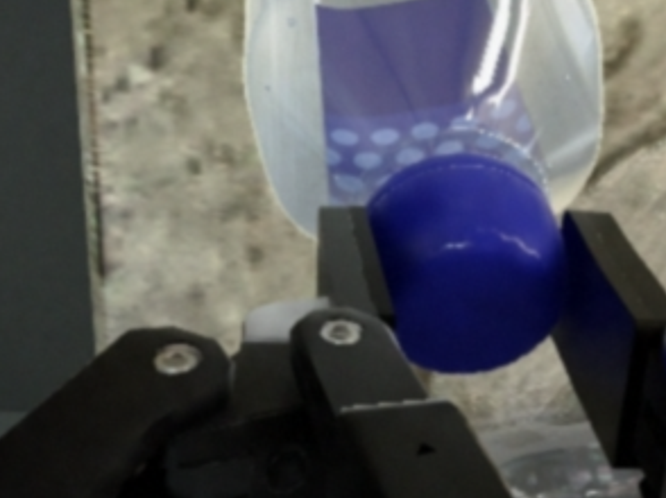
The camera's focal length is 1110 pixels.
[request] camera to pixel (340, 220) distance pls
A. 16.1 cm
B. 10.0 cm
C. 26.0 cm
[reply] A
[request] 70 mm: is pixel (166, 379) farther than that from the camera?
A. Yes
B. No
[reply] A
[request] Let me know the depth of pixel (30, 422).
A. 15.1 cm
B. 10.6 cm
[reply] B
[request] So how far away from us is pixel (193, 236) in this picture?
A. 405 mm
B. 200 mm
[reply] A
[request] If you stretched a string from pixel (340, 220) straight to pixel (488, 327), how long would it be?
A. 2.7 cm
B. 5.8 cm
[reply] A
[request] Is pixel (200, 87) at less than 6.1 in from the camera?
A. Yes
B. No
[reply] B
